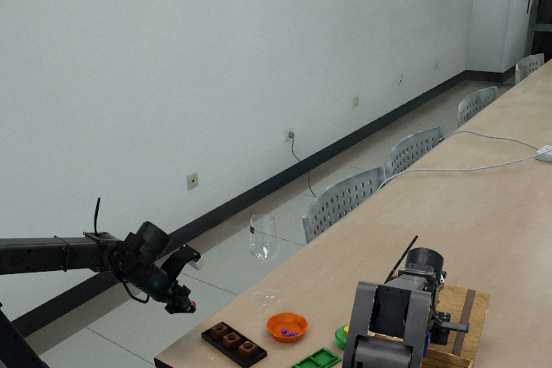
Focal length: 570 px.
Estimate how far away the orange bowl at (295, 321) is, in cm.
129.3
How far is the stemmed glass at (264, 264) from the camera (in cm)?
145.0
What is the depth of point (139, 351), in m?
2.468
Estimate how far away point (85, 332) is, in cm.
262.0
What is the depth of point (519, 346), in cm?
121.0
